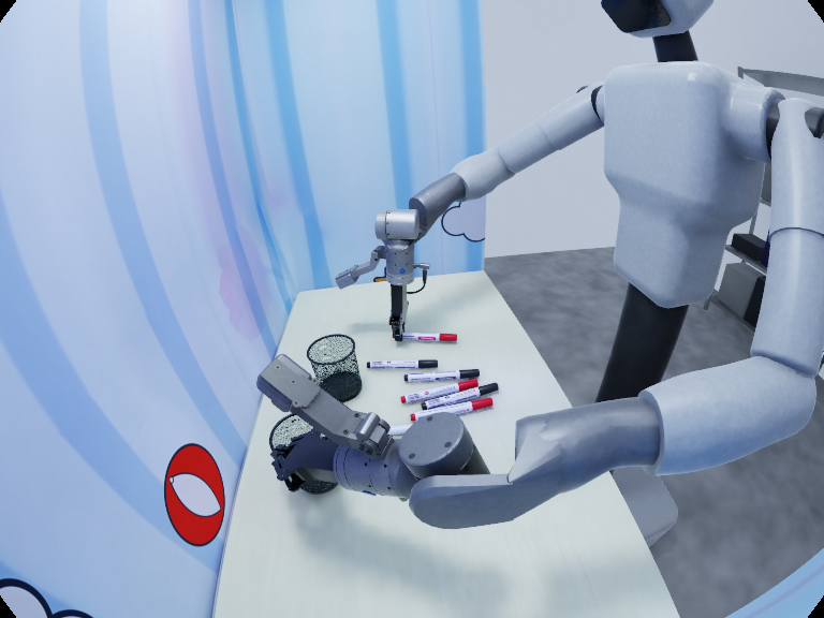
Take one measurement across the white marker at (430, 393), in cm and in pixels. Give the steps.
True size: about 10.8 cm
Edges: (401, 400), (458, 387)
Size in pixels = sqrt((458 - 401)^2 + (400 - 387)^2) = 58 px
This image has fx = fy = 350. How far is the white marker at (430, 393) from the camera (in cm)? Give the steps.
Depth = focal length * true size / size in pixels = 350 * 10.8 / 58 = 65.2 cm
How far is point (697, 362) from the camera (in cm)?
154.7
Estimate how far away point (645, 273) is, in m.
0.470
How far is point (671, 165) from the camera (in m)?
0.344
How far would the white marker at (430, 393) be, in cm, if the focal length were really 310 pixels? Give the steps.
Depth = focal length * true size / size in pixels = 310 * 10.8 / 58 = 57.7 cm
